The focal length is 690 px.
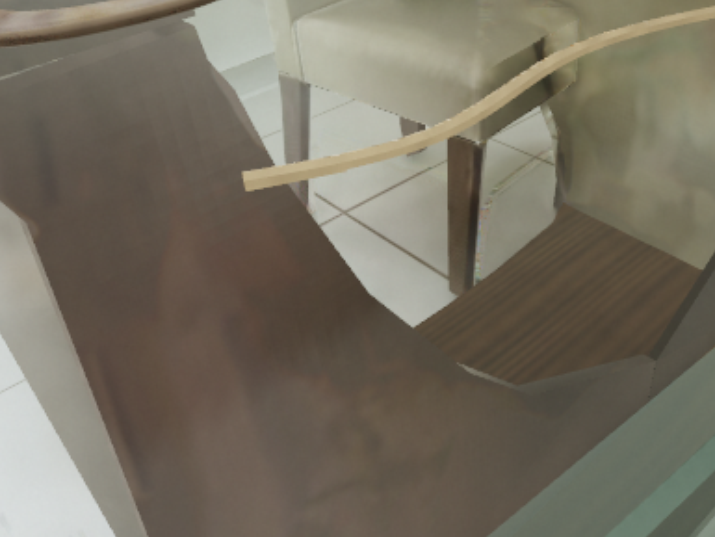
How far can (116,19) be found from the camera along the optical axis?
221 millimetres

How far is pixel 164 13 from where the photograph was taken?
22.8 cm

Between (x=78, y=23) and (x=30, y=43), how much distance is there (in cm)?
1.7

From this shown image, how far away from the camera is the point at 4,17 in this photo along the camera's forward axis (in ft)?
0.741

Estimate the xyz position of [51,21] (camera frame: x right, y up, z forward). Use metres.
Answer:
(-0.097, 0.079, 0.218)

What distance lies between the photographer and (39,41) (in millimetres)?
219

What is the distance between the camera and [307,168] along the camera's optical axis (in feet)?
0.446

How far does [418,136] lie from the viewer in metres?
0.141

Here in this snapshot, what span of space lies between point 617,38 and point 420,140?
0.070m

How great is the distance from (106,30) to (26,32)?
0.077 feet

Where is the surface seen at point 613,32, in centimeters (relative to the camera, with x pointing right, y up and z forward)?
(6.6, 6.1, 17.3)

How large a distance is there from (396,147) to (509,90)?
0.034 meters

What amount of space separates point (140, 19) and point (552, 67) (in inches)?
5.41

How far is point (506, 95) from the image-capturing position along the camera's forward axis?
152 millimetres

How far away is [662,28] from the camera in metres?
0.175

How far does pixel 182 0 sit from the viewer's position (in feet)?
0.751

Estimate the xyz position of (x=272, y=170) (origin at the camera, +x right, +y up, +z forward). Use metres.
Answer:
(-0.017, 0.020, 0.136)
